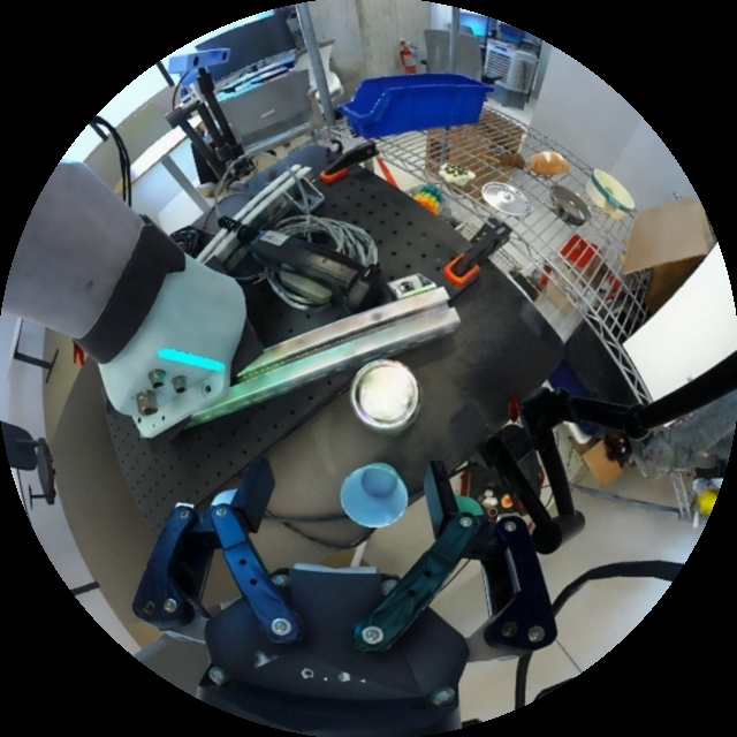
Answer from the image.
Query: Could you tell me the width of the metallic container at (387,409)?
Result: The metallic container at (387,409): about 57 mm.
Query: Please report the distance between the lens and the light blue cup at (365,499).
Result: That's 227 mm.
Query: Need the closer of the metallic container at (387,409) and the silver pot lid at (495,190) to the camera.
Result: It looks like the metallic container is nearer.
Query: Can you tell how far the blue plastic bin at (437,93) is from the camera?
Result: Roughly 311 mm.
